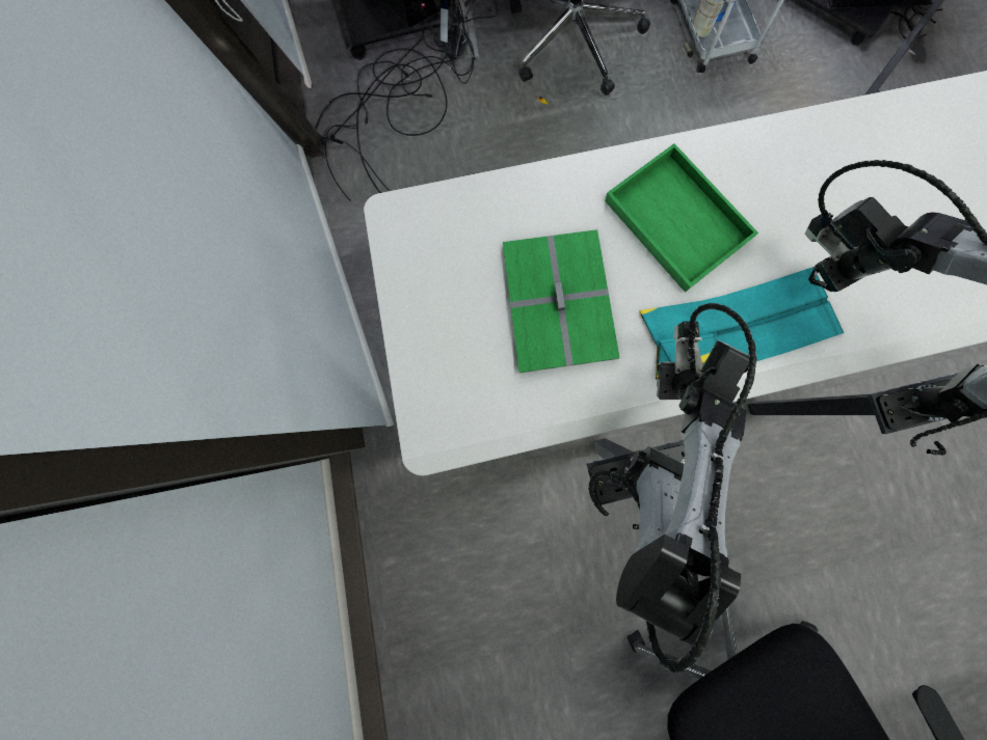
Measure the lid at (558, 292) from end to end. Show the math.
Actual size ≈ 29.9 cm
Endpoints: (551, 235), (569, 366)
Size in the image = √((569 - 551)² + (366 - 235)²) = 132 px
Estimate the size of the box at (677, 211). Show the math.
Actual size ≈ 28.7 cm
Endpoints: (639, 168), (721, 262)
Size in the image = √((721 - 639)² + (262 - 168)²) = 125 px
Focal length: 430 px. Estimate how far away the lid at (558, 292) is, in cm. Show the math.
Depth = focal length · actual size / size in the image = 430 · 29.9 / 132 = 97.4 cm
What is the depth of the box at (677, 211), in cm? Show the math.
Depth = focal length · actual size / size in the image = 430 · 28.7 / 125 = 98.7 cm
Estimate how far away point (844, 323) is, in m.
0.956
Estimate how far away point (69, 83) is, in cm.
76.1
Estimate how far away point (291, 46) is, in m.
1.498
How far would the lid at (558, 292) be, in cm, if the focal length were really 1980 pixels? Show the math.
Depth = focal length · actual size / size in the image = 1980 · 29.9 / 132 = 448.5 cm
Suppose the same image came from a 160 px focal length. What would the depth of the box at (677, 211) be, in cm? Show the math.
Depth = focal length · actual size / size in the image = 160 · 28.7 / 125 = 36.7 cm
